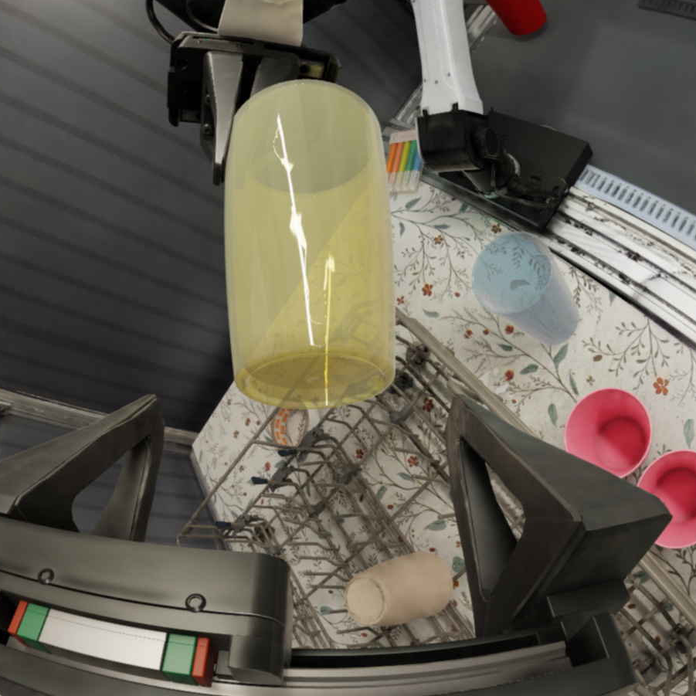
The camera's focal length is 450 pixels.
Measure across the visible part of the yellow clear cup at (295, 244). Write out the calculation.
Physical size ~ 6.8 cm
Edges: (224, 247), (393, 240)
Size in the image = sqrt((393 - 224)**2 + (247 - 240)**2) = 169 px
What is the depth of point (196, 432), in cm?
100.7
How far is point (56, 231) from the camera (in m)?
0.608
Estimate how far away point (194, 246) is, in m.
0.739
